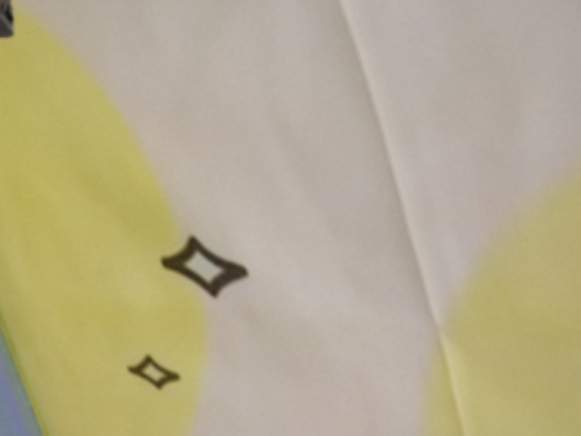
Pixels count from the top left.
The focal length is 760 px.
Input: Where's the point at <6, 365> relative to you, gripper frame, all three ways? In cm, please. A rough figure will do. Leave out the unit. Count right and up and forward as positive.
Output: (-11, -7, +20)
